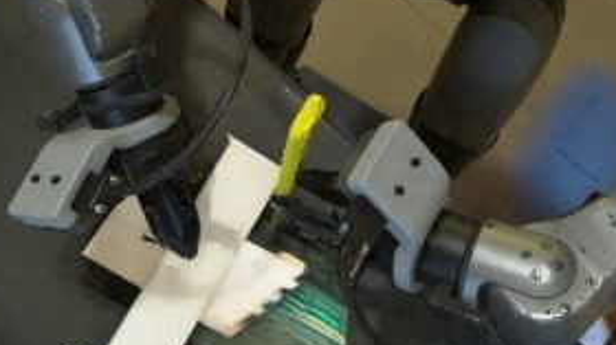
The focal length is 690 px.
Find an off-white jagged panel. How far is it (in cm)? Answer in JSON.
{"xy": [249, 286], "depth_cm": 50.0}
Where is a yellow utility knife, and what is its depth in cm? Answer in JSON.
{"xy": [306, 117], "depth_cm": 39.8}
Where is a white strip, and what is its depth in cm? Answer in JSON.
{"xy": [172, 310], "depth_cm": 48.6}
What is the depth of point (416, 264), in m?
0.405
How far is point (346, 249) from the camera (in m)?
0.354
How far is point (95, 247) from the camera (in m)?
0.497
